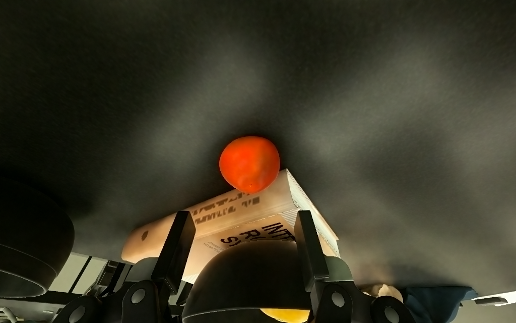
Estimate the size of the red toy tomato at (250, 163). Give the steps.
True span ~ 4.5 cm
Edge pixels: (230, 184), (271, 142)
Span in pixels = sqrt((271 - 230)**2 + (184 - 142)**2) = 59 px
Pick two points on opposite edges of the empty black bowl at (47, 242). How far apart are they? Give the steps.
True span ~ 6.4 cm
Edge pixels: (14, 249), (47, 196)
Span in pixels = sqrt((47 - 14)**2 + (249 - 196)**2) = 62 px
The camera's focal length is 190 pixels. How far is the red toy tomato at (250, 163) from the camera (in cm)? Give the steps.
Depth = focal length * true span / span in pixels = 190 * 4.5 / 59 = 14.5 cm
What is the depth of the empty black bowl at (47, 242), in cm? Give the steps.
Depth = focal length * true span / span in pixels = 190 * 6.4 / 62 = 19.6 cm
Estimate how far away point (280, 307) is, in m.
0.123
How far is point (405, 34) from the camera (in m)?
0.109
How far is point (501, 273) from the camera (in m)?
0.411
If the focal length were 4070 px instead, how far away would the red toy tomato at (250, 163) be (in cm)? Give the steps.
Depth = focal length * true span / span in pixels = 4070 * 4.5 / 59 = 310.4 cm
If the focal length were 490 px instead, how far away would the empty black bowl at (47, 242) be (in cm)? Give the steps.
Depth = focal length * true span / span in pixels = 490 * 6.4 / 62 = 50.6 cm
